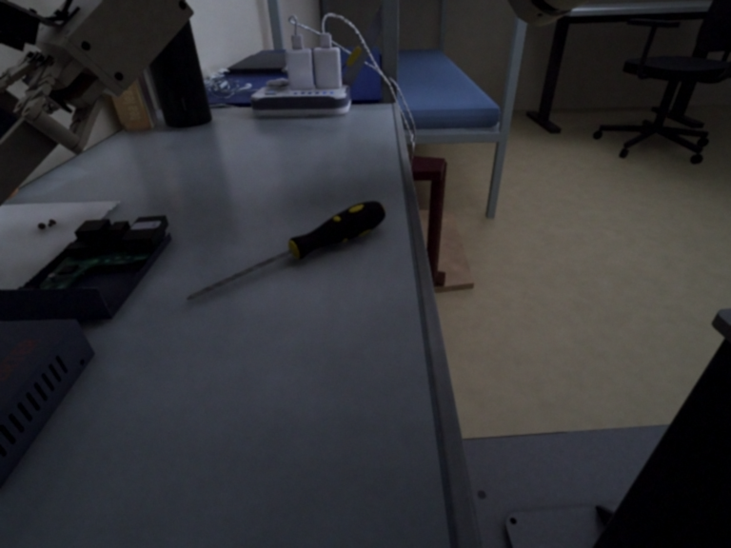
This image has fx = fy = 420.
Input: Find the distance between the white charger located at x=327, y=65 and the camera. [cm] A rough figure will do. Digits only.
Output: 63
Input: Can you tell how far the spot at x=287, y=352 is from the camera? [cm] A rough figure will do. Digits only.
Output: 22
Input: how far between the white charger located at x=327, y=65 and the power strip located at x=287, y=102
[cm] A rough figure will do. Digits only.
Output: 8
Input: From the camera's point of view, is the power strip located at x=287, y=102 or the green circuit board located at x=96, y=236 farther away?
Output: power strip
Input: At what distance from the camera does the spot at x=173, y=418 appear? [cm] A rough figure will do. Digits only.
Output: 19
